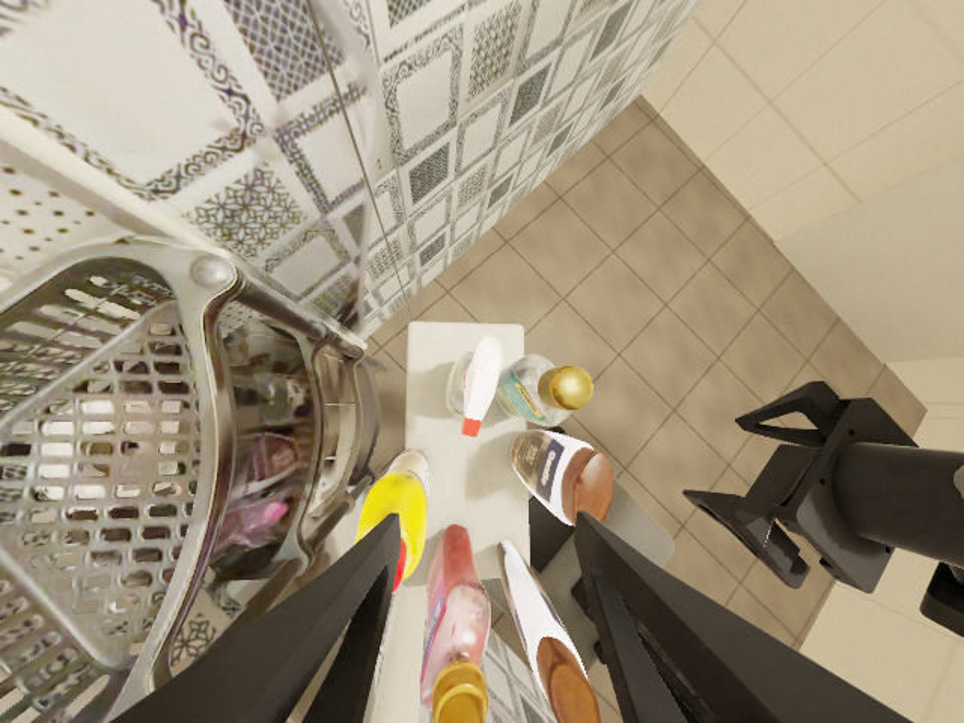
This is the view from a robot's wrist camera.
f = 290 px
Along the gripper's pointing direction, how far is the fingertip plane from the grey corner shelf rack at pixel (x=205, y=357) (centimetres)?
about 13 centimetres

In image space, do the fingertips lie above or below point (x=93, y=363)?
below

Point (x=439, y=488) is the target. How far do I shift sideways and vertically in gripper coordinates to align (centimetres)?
6 centimetres to the left; 22 centimetres down

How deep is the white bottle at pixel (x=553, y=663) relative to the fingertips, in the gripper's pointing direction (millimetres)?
about 79 millimetres

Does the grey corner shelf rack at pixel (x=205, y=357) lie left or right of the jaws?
left

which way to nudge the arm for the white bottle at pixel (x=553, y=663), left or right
right

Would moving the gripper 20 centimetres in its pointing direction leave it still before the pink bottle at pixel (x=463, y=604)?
no

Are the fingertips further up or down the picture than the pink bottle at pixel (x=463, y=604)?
up

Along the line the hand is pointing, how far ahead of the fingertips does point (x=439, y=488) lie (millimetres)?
about 293 millimetres

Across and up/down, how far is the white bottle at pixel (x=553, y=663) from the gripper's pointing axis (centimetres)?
6 centimetres to the right; 22 centimetres down

